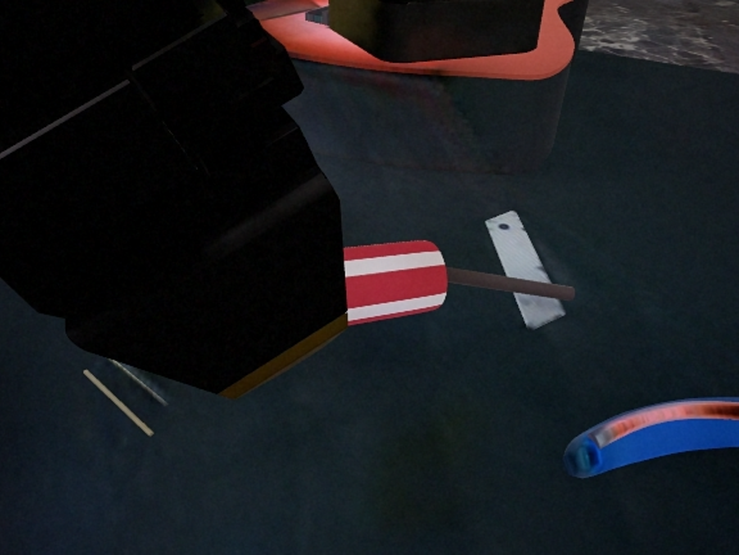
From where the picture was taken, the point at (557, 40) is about 34.1 centimeters away.
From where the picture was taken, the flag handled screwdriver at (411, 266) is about 18.5 centimeters away.
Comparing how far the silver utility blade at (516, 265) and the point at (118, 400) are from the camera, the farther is the silver utility blade at (516, 265).
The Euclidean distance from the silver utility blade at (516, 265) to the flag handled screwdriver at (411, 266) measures 9.5 centimeters.
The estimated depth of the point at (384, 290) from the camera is 18.1 centimeters.
